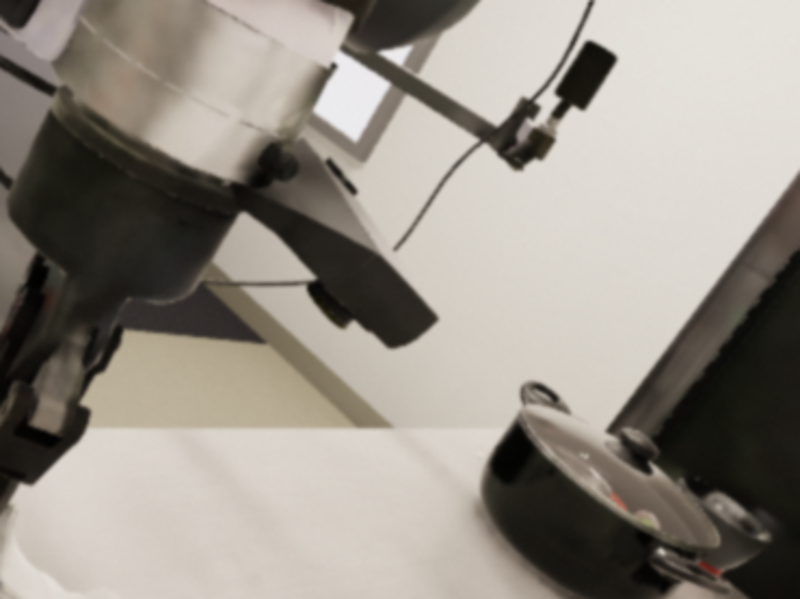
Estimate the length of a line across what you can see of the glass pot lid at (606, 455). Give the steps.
True size ≈ 24.6 cm
Edge pixels: (535, 402), (719, 540)
Size in pixels = sqrt((719 - 535)^2 + (540 - 402)^2) = 230 px
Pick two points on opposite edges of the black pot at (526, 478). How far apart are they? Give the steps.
True size ≈ 22.9 cm
Edge pixels: (486, 461), (669, 598)
Size in pixels = sqrt((669 - 486)^2 + (598 - 461)^2) = 229 px
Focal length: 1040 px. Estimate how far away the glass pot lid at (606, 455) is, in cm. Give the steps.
Distance = focal length * true size / size in pixels = 1040 * 24.6 / 230 = 111.2 cm
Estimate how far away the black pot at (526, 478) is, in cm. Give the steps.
Distance = focal length * true size / size in pixels = 1040 * 22.9 / 229 = 104.0 cm
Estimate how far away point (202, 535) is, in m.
0.802
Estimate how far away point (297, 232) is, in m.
0.349
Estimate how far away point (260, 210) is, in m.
0.349
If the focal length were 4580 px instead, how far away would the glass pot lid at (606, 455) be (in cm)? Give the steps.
Distance = focal length * true size / size in pixels = 4580 * 24.6 / 230 = 489.9 cm
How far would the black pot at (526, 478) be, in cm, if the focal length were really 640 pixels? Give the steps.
Distance = focal length * true size / size in pixels = 640 * 22.9 / 229 = 64.0 cm
